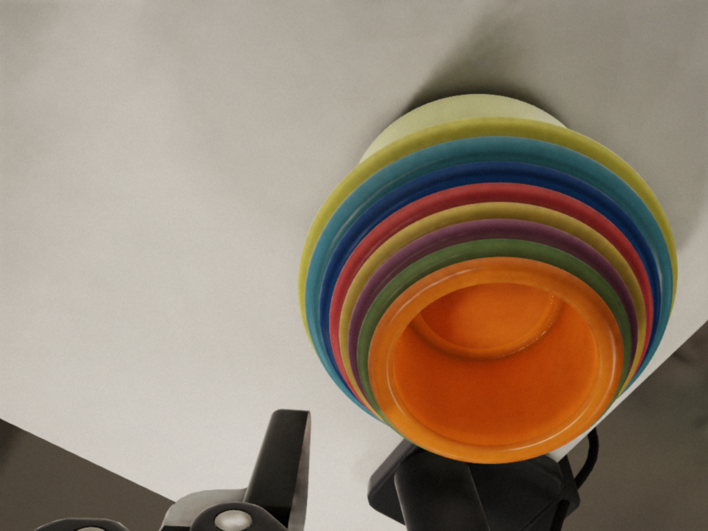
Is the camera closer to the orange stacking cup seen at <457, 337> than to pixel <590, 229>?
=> No
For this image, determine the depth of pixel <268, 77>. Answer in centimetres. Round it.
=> 22 centimetres, roughly.
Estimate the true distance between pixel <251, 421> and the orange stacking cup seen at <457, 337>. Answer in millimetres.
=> Roughly 101 millimetres.
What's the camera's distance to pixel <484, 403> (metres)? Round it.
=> About 0.19 metres from the camera.
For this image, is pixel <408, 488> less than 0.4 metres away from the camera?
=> Yes
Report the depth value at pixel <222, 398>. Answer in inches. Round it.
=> I'd estimate 11 inches.
